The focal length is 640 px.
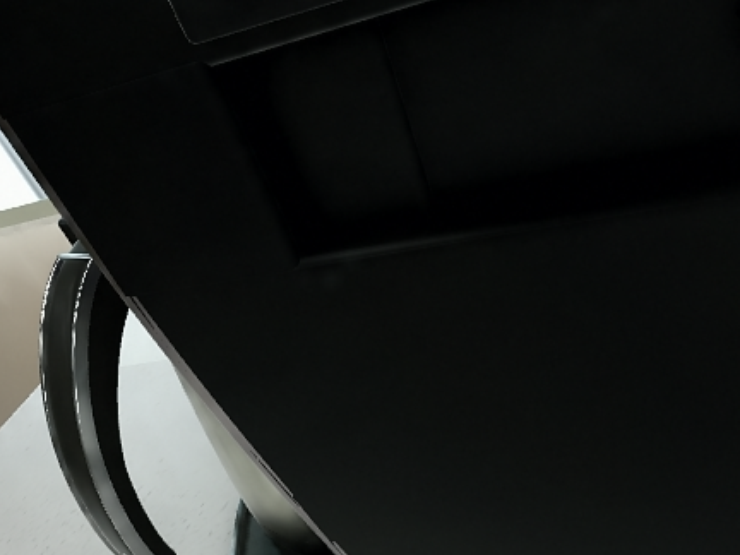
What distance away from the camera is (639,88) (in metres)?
0.126

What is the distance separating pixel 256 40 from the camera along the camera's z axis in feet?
0.423

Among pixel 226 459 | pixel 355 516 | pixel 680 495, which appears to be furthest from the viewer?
pixel 226 459

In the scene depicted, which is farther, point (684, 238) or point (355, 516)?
point (355, 516)

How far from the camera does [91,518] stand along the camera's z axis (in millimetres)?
234

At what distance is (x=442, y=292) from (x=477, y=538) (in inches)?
3.85

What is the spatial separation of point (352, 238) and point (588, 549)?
0.403 ft

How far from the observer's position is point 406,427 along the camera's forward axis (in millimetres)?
179

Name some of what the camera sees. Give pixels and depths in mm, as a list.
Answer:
- coffee carafe [105,483]: 217 mm

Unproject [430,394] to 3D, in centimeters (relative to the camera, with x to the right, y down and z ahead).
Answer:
(1.6, 3.2, 17.0)

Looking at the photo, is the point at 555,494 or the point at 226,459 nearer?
the point at 555,494

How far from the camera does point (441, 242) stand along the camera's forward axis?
14.3cm

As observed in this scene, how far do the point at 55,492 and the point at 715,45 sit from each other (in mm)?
464

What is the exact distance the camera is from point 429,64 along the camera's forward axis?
136 mm

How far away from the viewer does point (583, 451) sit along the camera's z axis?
0.166 metres

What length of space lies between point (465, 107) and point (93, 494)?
0.581ft

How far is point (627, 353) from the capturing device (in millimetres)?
145

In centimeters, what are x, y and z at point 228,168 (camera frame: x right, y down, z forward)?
(-3.0, -2.3, 14.7)
